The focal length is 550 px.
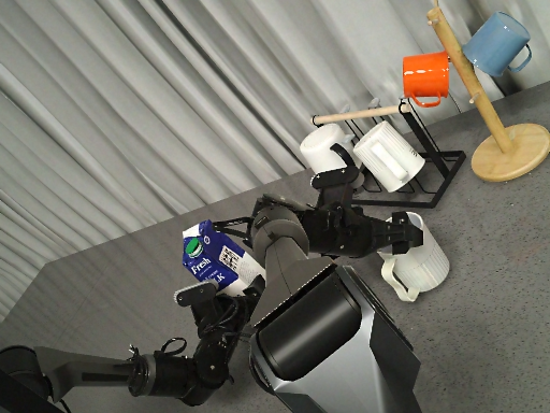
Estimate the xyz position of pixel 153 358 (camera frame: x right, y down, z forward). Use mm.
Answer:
(-169, 211, 763)

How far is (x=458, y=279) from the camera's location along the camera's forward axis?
80.3 cm

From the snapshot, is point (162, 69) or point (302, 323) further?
point (162, 69)

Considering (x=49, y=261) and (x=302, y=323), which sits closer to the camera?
(x=302, y=323)

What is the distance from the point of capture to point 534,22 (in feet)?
3.05

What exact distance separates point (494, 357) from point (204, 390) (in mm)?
395

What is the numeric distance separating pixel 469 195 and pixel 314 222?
0.39 m

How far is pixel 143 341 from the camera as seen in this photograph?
1.24m

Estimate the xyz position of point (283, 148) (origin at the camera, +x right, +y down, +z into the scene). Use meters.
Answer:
(0.019, -0.139, 1.327)

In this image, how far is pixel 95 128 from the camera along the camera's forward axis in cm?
151.9

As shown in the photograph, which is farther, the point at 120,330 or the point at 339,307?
the point at 120,330

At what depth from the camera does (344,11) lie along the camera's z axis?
1.02 meters

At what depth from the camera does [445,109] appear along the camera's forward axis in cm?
116.9

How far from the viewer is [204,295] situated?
87.5cm

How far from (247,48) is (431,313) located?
0.66m

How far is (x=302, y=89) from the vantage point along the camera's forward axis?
1.26 metres

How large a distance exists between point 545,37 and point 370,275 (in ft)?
1.67
